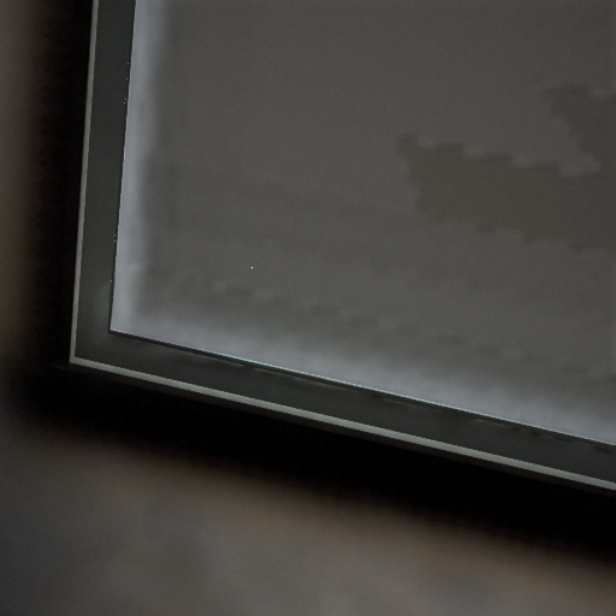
Work out how far the spot at pixel (0,185) is from the camera's viewpoint. (Unit: m) A rough figure will do. Number only.
Answer: 2.9
What's the camera depth reading for the spot at pixel (355,614) (m)? A rough figure will do. Number only.
Answer: 3.1
How far does the camera sit from the spot at pixel (12,474) (m)? A rough figure will do. Number only.
Answer: 3.1
Tell me the distance from the viewpoint to the spot at pixel (556,484). (Unit: m) A rough figure will do. Number only.
Answer: 2.8
If I'm looking through this camera, how far away is the spot at pixel (407,568) (m)? A rough figure will do. Number only.
Answer: 3.0
Based on this photo, what's the distance between the spot at pixel (0,185) and the spot at pixel (355,614) (m)? A rough figure will do. Number only.
Answer: 1.0
